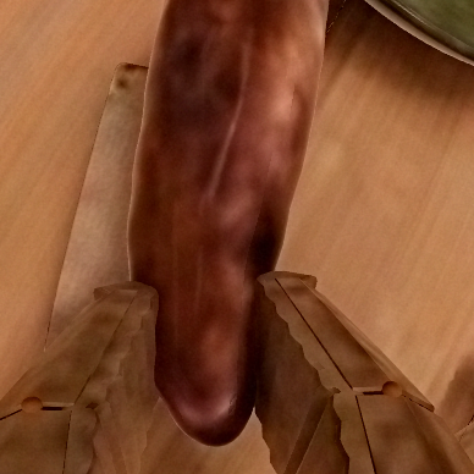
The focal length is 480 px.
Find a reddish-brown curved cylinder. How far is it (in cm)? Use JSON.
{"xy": [220, 191], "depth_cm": 9.2}
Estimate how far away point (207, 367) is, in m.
0.096
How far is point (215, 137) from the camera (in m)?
0.091
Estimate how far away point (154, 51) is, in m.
0.104
